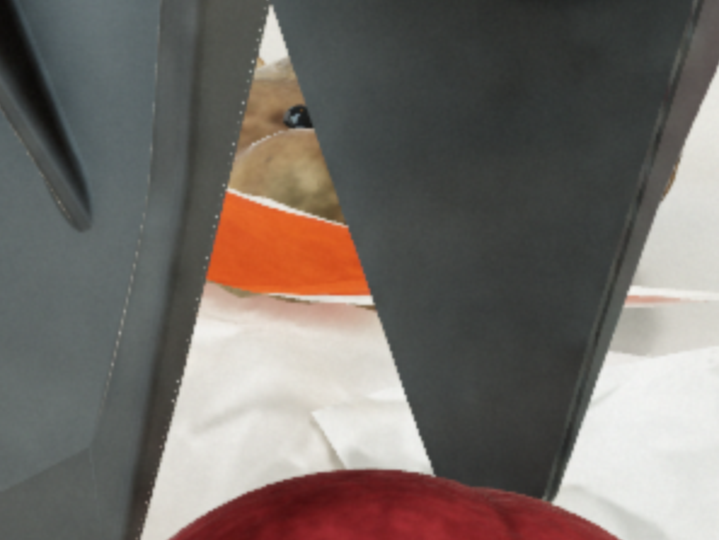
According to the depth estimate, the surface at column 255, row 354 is 393 millimeters from the camera.
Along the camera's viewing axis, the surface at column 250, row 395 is 389 millimeters out.
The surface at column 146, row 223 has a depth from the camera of 262 millimeters.
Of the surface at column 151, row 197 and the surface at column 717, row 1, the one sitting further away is the surface at column 717, row 1.
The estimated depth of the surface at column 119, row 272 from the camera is 266 millimeters.
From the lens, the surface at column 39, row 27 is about 268 millimeters away.
